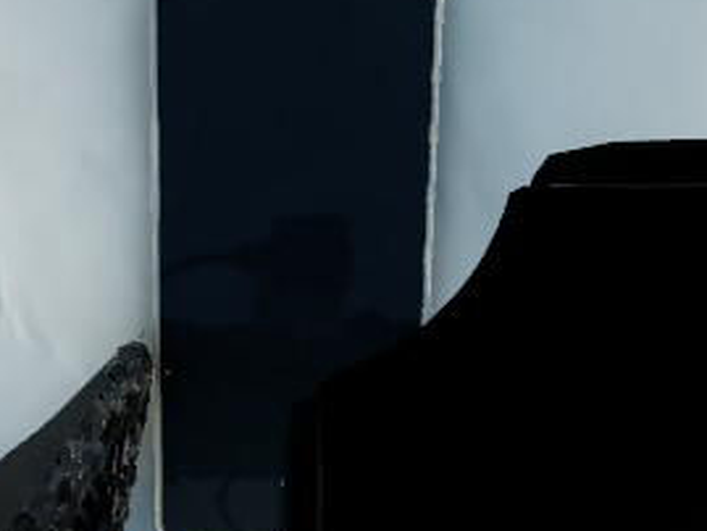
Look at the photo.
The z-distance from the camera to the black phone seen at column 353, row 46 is 11 centimetres.
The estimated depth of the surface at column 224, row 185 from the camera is 11 centimetres.
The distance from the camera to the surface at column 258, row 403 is 12 centimetres.
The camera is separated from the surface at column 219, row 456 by 12 centimetres.
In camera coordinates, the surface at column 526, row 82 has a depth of 14 centimetres.
